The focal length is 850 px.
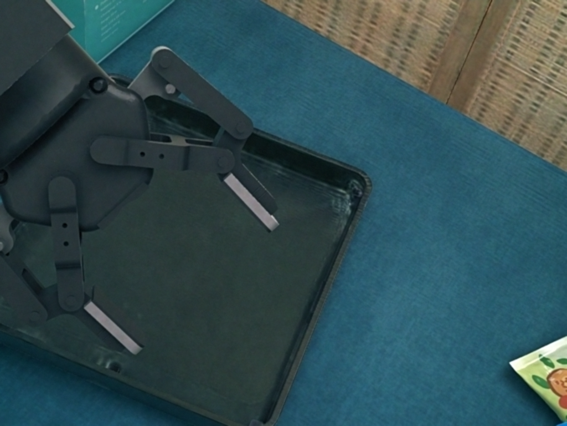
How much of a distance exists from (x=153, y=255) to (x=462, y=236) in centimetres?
29.1

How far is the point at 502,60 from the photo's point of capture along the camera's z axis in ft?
3.794

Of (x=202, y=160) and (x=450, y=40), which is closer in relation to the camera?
(x=202, y=160)

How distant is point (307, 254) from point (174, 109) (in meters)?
0.193

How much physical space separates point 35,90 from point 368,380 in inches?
16.62

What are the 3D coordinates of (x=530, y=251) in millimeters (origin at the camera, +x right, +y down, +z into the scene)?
(235, 37, 809)

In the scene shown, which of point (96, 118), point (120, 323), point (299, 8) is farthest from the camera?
point (299, 8)

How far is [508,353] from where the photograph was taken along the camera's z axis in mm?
737

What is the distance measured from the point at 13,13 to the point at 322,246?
0.484 m

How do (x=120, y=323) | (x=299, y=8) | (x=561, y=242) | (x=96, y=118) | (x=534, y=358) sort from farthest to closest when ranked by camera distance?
1. (x=299, y=8)
2. (x=561, y=242)
3. (x=534, y=358)
4. (x=120, y=323)
5. (x=96, y=118)

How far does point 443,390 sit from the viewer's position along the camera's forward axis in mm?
705

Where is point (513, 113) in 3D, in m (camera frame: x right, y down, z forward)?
(0.324, -0.140, 1.202)

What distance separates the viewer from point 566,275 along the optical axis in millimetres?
798

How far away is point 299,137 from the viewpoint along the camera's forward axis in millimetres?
852

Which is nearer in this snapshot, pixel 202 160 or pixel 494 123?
pixel 202 160

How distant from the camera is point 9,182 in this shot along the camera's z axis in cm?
39.9

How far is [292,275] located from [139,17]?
0.337 metres

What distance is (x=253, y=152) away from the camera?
2.685ft

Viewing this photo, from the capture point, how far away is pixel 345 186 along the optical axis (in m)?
0.807

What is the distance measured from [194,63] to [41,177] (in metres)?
0.510

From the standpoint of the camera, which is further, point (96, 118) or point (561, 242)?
point (561, 242)

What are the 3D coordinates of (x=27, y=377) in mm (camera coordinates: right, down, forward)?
(-198, 127, 657)

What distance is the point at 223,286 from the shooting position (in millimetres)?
729
